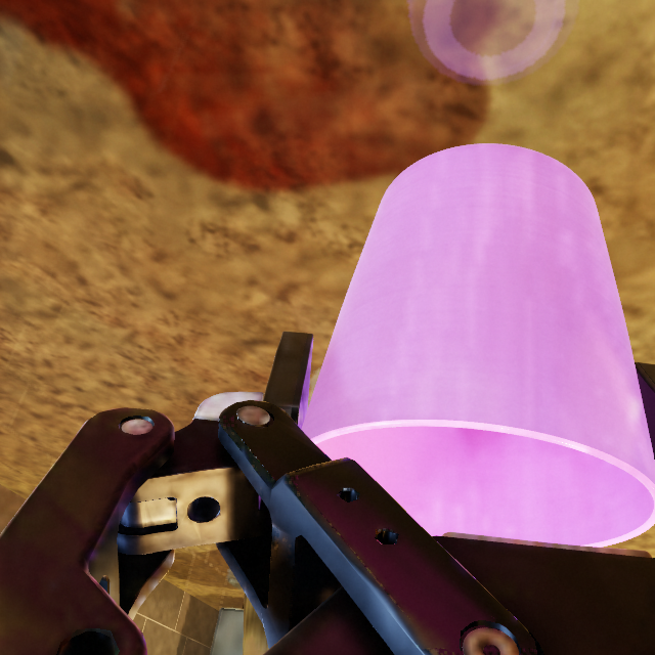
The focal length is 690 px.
The photo places the spot at pixel x=10, y=635 at a depth of 0.071 meters.
The straight-line distance between the spot at pixel x=10, y=635 and the spot at pixel x=226, y=180 is 0.207 meters.
Seen from the camera, the spot at pixel x=23, y=98 lies at a depth of 0.241 meters.
